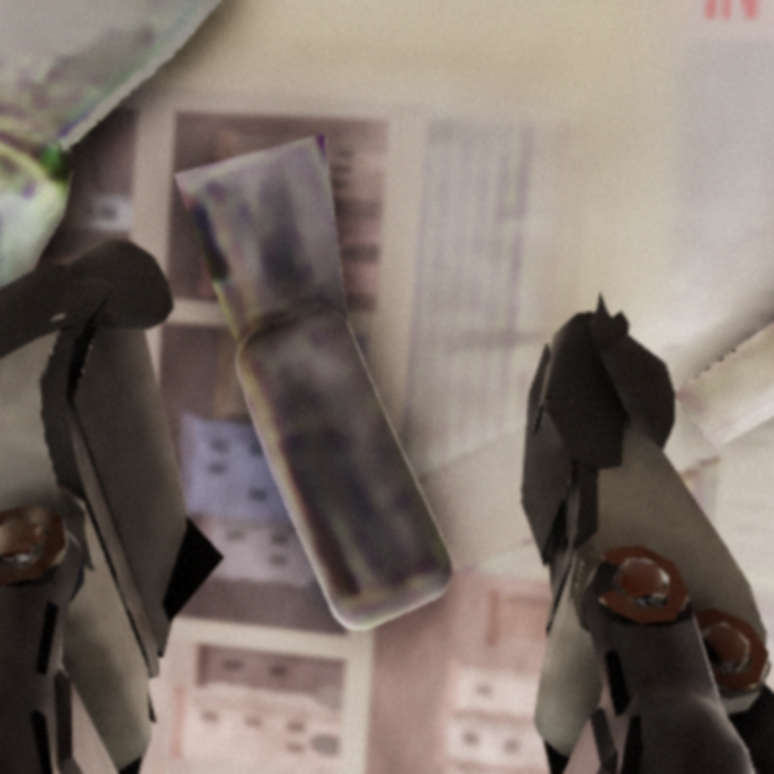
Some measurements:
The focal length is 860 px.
In image terms, is the wooden handled chisel at (x=730, y=391) left of the end effector? Return a boolean. Answer: false
L/R offset to the small dark scraper at (x=308, y=452) from the tips (centimeters)? Answer: left: 0.9 cm
What distance lies between point (x=697, y=387) and the tips of the gripper (centimeters)? Answer: 7.4 cm
How far away along the pointing direction is the wooden handled chisel at (x=730, y=391) from the gripper fingertips (centimeters)? Answer: 1.7 cm
how far is the small dark scraper at (x=308, y=452) in front of gripper along the direction its pointing
Give it in centimeters. Answer: 0.8 cm
